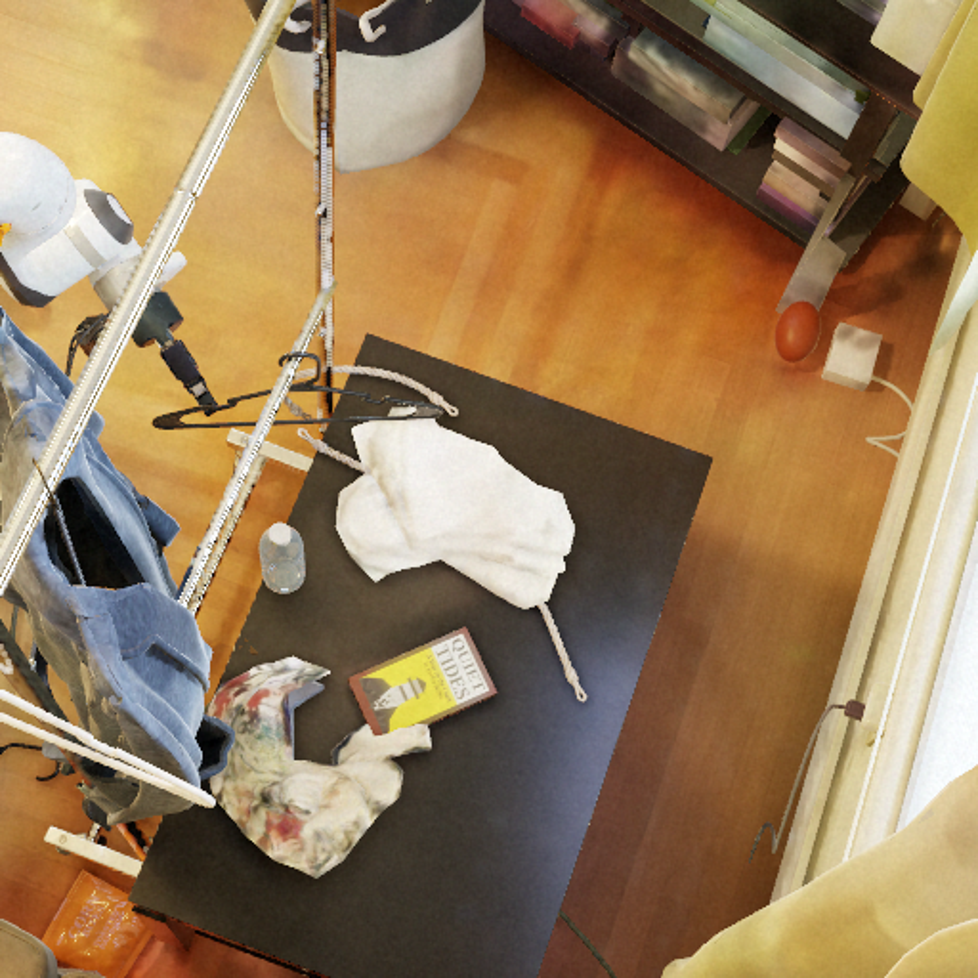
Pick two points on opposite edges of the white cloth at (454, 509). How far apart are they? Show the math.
Real size ~ 34.1 cm
Endpoints: (342, 489), (574, 531)
Size in the image = sqrt((574 - 342)**2 + (531 - 489)**2) = 236 px
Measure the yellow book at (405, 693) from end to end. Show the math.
Real size ~ 18.7 cm
Endpoints: (361, 713), (482, 660)
Size in the image = sqrt((482 - 361)**2 + (713 - 660)**2) = 132 px
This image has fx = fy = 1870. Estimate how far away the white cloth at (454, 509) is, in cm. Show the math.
Distance = focal length * real size / size in the image = 1870 * 34.1 / 236 = 270.2 cm
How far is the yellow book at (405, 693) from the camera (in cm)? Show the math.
Distance = focal length * real size / size in the image = 1870 * 18.7 / 132 = 264.9 cm
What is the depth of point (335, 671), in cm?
265.7
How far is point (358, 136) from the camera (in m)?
3.356
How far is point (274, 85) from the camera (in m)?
3.375
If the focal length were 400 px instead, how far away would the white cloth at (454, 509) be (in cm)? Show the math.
Distance = focal length * real size / size in the image = 400 * 34.1 / 236 = 57.8 cm
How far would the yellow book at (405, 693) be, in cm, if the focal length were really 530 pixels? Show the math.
Distance = focal length * real size / size in the image = 530 * 18.7 / 132 = 75.1 cm
